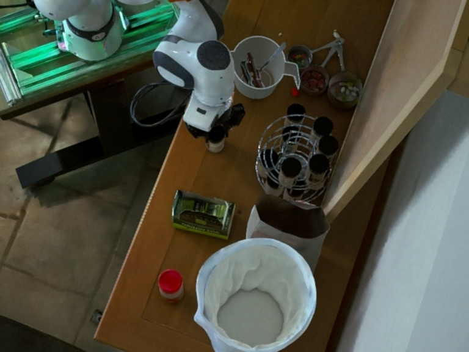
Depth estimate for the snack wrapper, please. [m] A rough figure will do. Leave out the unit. 2.6
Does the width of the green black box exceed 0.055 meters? Yes
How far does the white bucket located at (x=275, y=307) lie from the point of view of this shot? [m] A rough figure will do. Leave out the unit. 2.5
